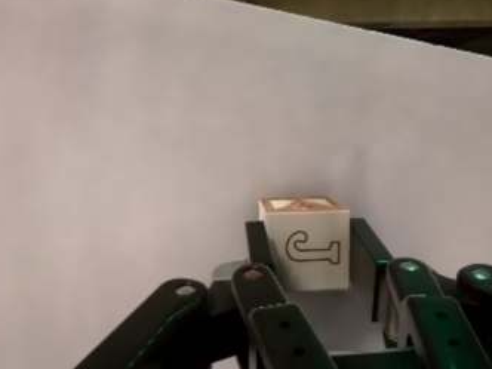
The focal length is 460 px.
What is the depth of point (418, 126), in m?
0.192
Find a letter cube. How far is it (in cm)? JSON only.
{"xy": [297, 228], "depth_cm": 16.1}
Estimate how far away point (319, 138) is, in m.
0.188
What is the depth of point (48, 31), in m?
0.173
